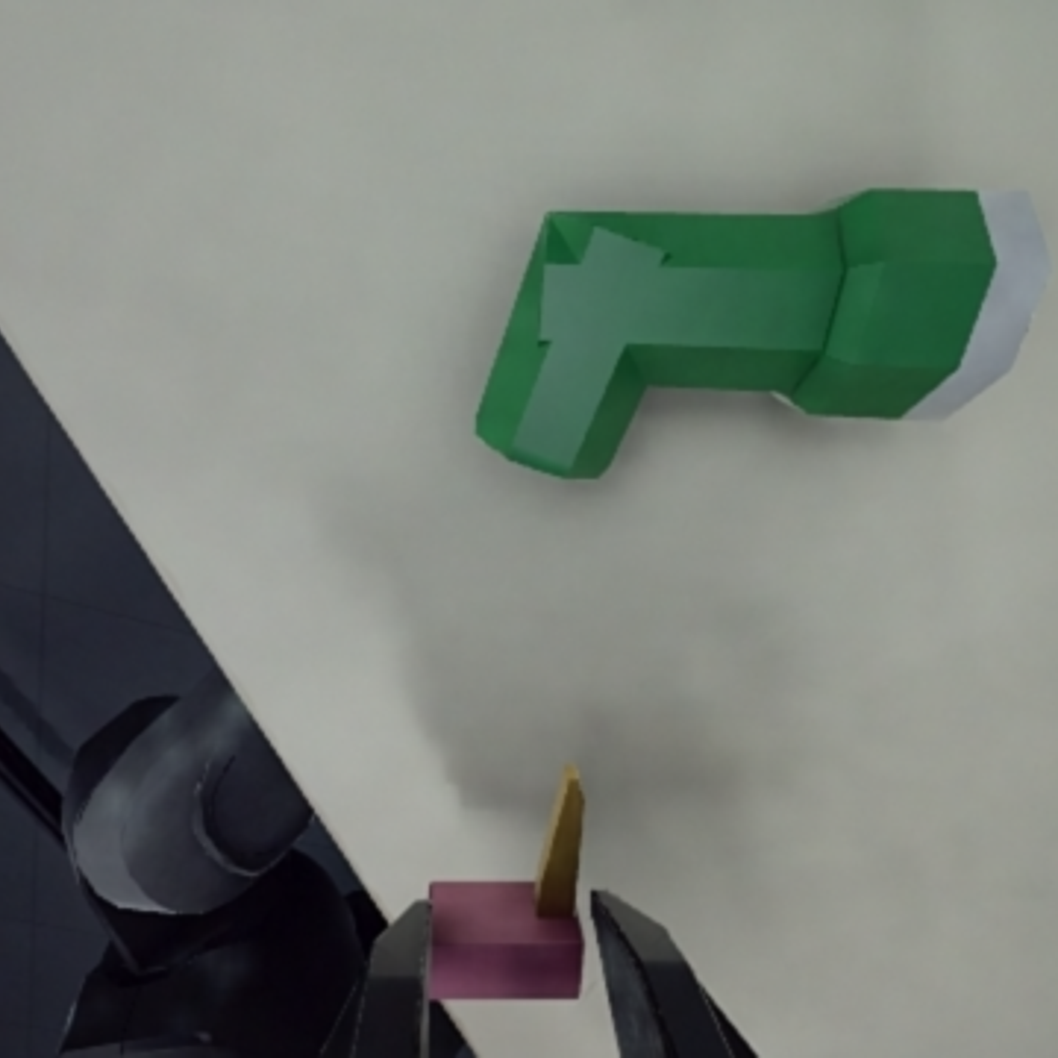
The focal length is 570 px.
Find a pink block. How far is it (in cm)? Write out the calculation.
Location: (486, 956)
Opposite edges: (429, 881), (575, 881)
Size in pixels = 575 − 429 = 146 px
Actual size ≈ 2.9 cm
Depth = focal length × actual size / size in pixels = 570 × 2.9 / 146 = 11.3 cm
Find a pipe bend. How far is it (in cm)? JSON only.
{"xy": [859, 345], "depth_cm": 7.0}
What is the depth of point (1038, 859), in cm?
15.8
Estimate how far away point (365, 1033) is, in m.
0.072
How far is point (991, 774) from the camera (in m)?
0.144
